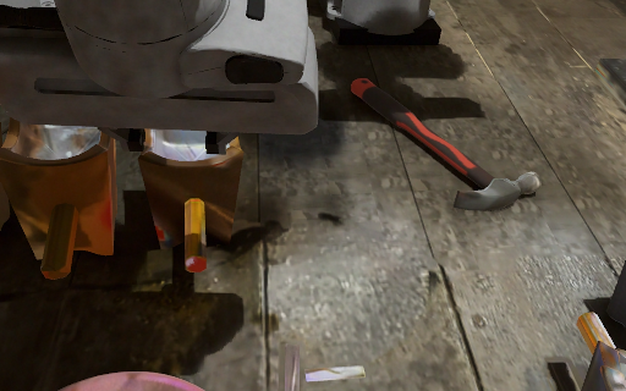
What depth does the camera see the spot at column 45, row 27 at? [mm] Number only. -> 339
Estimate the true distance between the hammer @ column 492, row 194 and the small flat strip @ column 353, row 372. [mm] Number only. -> 278
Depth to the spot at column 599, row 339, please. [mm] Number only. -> 482
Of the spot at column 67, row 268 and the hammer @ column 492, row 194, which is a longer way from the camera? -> hammer @ column 492, row 194
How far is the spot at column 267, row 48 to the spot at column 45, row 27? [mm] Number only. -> 124
